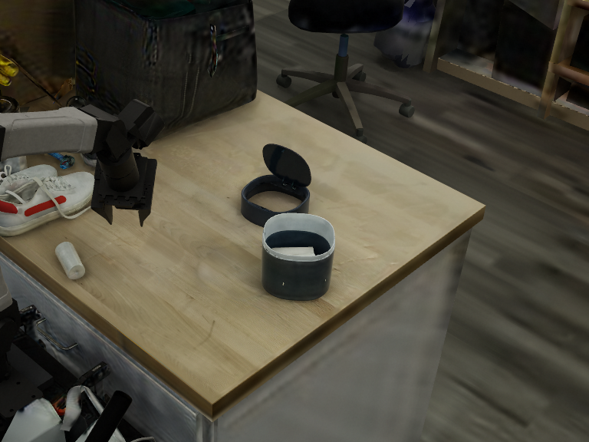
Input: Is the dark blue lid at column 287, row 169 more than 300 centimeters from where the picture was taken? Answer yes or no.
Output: No
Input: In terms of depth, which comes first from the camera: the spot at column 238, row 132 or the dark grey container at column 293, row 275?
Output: The dark grey container at column 293, row 275
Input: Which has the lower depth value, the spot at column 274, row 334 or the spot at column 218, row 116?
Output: The spot at column 274, row 334
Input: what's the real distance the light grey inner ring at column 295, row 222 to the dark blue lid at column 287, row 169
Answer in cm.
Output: 19 centimeters
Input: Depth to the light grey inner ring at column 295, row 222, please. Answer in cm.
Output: 169 centimeters
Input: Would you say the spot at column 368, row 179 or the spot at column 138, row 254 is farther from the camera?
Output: The spot at column 368, row 179
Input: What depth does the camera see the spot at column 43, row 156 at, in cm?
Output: 198 centimeters
